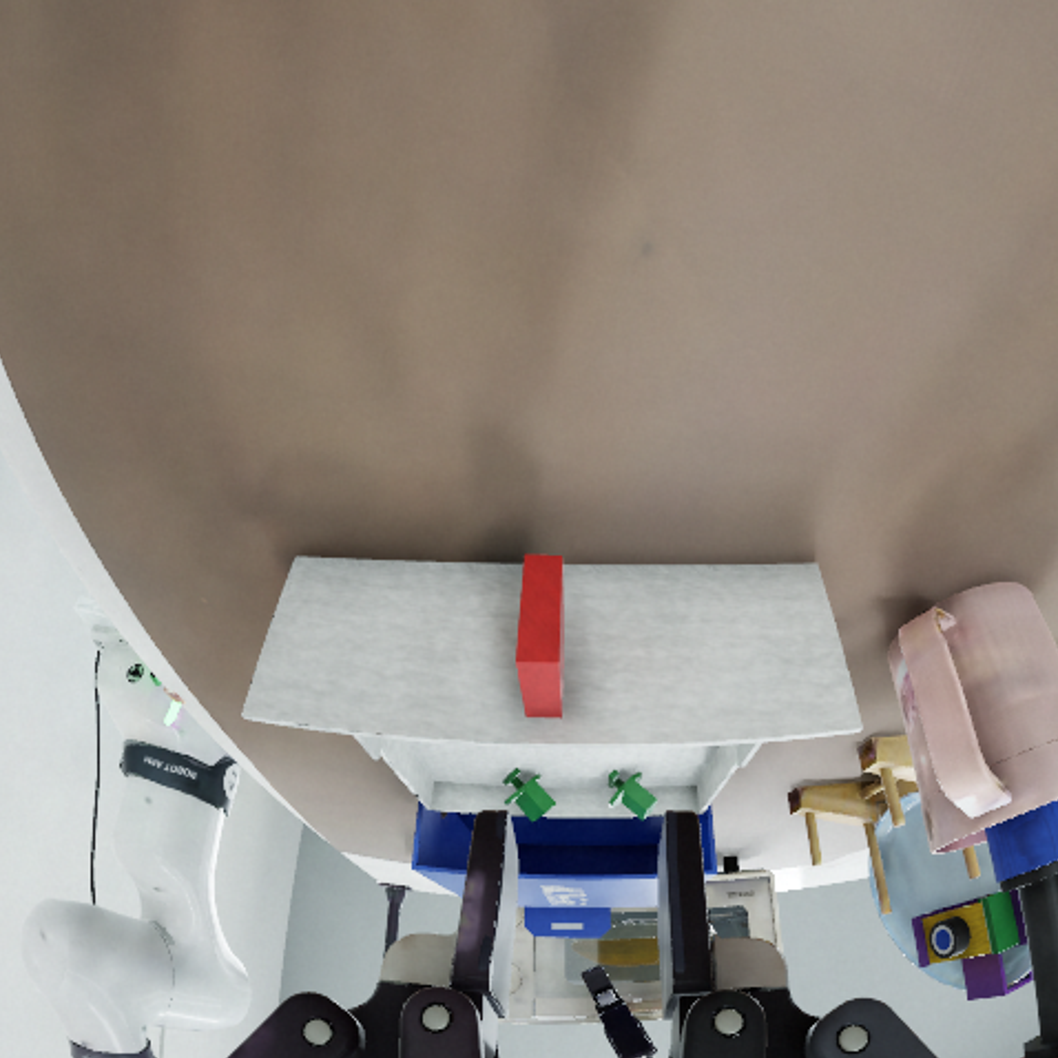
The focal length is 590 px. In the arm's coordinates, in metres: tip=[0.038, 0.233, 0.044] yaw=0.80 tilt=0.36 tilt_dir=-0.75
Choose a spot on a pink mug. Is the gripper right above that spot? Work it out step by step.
Pink mug: pixel (948, 667)
Spot straight below the gripper: (585, 497)
Error right in the image: about 0.126 m
Error up in the image: about -0.045 m
Image right, in the arm's axes = (cos(yaw), sin(yaw)) = (cos(0.80), sin(0.80)) = (0.697, 0.717)
Image up, in the arm's axes = (-sin(yaw), cos(yaw)) = (-0.717, 0.697)
Move = error right * image right + error up * image up = 0.126 * (0.697, 0.717) + (-0.045) * (-0.717, 0.697) = (0.120, 0.059) m
New position = tip + move = (0.038, 0.233) + (0.120, 0.059) = (0.158, 0.292) m
Length of the move = sqrt(0.120^2 + 0.059^2) = 0.134 m
Lined up (within 0.02 m)? 0.134 >= 0.02, so no
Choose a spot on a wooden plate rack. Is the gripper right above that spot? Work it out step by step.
Wooden plate rack: pixel (886, 762)
Spot straight below the gripper: (585, 497)
Error right in the image: about 0.189 m
Error up in the image: about -0.225 m
Image right, in the arm's axes = (cos(yaw), sin(yaw)) = (cos(0.80), sin(0.80)) = (0.697, 0.717)
Image up, in the arm's axes = (-sin(yaw), cos(yaw)) = (-0.717, 0.697)
Move = error right * image right + error up * image up = 0.189 * (0.697, 0.717) + (-0.225) * (-0.717, 0.697) = (0.293, -0.021) m
New position = tip + move = (0.038, 0.233) + (0.293, -0.021) = (0.331, 0.212) m
Length of the move = sqrt(0.293^2 + (-0.021)^2) = 0.294 m
Lined up (within 0.02 m)? 0.294 >= 0.02, so no
